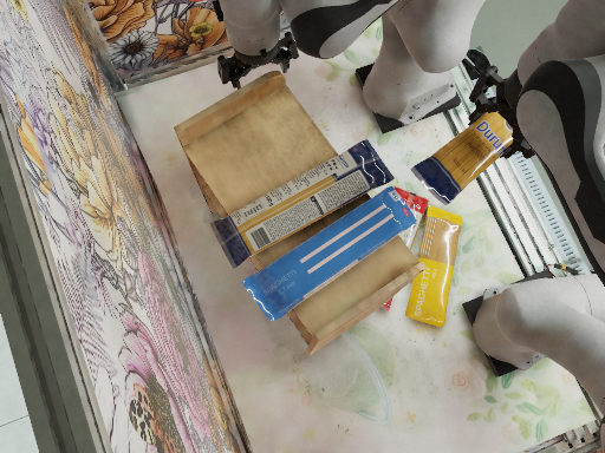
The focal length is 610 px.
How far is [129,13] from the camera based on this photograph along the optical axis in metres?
1.330

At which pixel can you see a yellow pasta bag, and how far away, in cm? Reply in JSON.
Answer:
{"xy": [428, 289], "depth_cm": 135.6}

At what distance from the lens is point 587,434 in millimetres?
1353

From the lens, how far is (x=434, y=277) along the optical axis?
1364 millimetres

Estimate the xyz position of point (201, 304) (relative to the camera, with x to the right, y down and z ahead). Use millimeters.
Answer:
(-223, 174, 1356)

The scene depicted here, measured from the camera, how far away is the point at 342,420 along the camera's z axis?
1.300m

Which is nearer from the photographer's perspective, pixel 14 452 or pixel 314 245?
pixel 314 245

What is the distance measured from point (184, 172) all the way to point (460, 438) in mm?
848

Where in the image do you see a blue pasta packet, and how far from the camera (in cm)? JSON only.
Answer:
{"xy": [357, 235], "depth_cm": 92.6}

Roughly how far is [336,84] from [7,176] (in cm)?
119.9

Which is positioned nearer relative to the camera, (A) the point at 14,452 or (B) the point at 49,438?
(B) the point at 49,438

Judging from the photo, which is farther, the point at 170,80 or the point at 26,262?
the point at 170,80

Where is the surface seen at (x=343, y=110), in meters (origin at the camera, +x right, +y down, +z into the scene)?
(0.099, -0.282, 1.484)

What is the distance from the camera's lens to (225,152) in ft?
3.267

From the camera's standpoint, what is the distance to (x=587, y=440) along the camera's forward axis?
4.457ft

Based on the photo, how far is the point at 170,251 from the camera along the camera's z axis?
4.598 feet

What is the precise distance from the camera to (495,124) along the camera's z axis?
0.907 m

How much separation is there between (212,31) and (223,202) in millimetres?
703

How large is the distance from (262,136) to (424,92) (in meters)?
0.538
